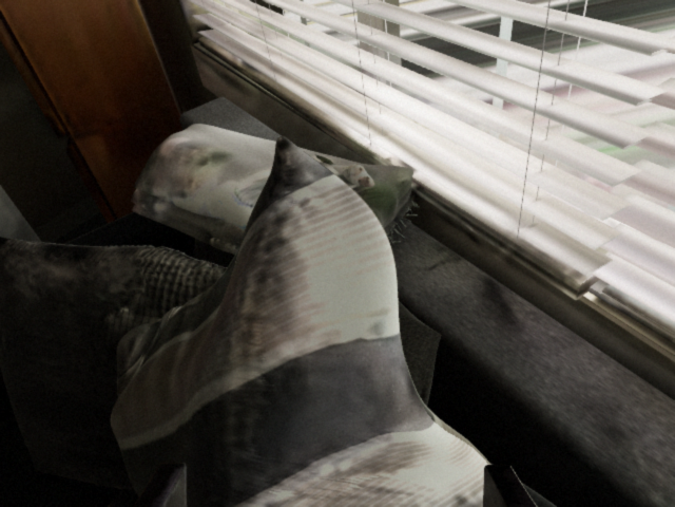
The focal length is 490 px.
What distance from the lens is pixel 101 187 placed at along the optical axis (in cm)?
138.8

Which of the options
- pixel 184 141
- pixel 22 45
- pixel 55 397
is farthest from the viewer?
pixel 22 45

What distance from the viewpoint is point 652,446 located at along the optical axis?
464mm

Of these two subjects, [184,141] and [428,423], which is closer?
[428,423]

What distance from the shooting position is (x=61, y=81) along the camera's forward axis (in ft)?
3.96

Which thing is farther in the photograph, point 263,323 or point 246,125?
point 246,125

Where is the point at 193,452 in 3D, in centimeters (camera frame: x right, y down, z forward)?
(-9.8, 13.6, 33.6)

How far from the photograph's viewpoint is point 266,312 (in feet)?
1.01

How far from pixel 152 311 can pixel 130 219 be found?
18.18 inches

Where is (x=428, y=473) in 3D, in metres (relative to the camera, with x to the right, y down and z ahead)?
(0.061, 0.148, 0.331)

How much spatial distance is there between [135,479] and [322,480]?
24.8 centimetres

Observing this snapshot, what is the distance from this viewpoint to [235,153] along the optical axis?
2.639ft

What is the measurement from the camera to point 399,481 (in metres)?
0.33

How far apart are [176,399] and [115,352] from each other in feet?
1.02

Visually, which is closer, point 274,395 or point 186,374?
point 274,395

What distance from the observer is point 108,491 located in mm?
851

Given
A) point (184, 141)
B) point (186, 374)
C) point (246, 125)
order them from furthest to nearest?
point (246, 125), point (184, 141), point (186, 374)

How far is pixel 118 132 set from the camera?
1368mm

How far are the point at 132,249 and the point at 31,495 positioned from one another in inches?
21.11

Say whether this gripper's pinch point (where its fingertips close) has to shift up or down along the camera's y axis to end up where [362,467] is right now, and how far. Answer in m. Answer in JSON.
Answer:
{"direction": "down", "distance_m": 0.073}

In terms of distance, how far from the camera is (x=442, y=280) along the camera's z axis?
0.64 meters

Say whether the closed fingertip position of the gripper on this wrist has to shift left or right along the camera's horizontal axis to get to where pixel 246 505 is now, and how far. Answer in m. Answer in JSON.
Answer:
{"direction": "left", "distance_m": 0.057}

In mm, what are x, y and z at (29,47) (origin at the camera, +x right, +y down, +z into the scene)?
(-707, -473, 1128)

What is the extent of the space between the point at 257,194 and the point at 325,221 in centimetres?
39.6

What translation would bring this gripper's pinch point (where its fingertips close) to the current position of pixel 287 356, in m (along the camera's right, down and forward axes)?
(-0.031, -0.002, 0.157)

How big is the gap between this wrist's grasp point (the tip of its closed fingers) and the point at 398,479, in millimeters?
194

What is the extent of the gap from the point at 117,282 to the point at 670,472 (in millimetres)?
646
